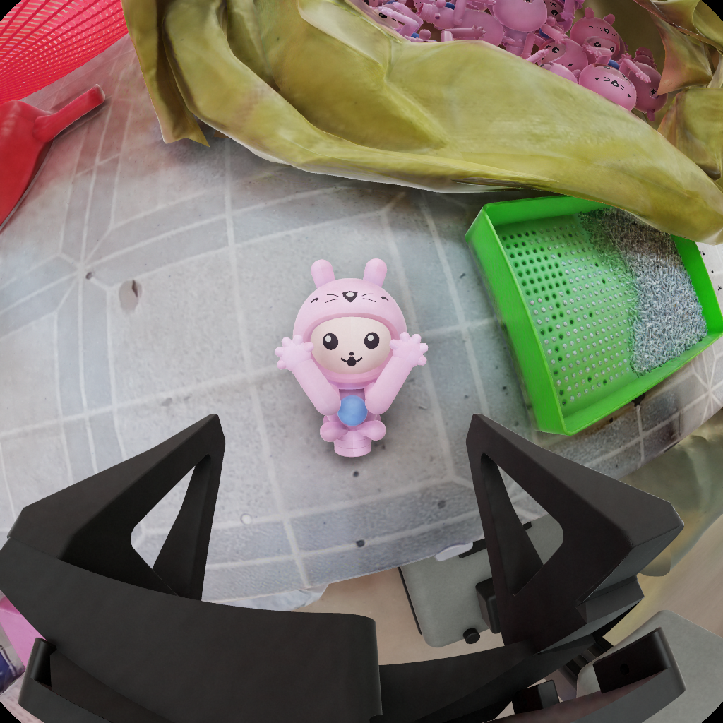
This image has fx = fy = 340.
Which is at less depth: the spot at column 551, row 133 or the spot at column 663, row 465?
The spot at column 551, row 133
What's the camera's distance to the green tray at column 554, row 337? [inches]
8.1 inches
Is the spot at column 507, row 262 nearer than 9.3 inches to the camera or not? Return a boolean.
True
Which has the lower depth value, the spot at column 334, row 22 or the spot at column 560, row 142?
The spot at column 334, row 22
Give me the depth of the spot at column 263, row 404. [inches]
7.9 inches
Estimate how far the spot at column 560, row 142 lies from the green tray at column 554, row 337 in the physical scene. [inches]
5.4 inches
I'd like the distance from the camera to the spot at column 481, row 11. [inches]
8.0 inches
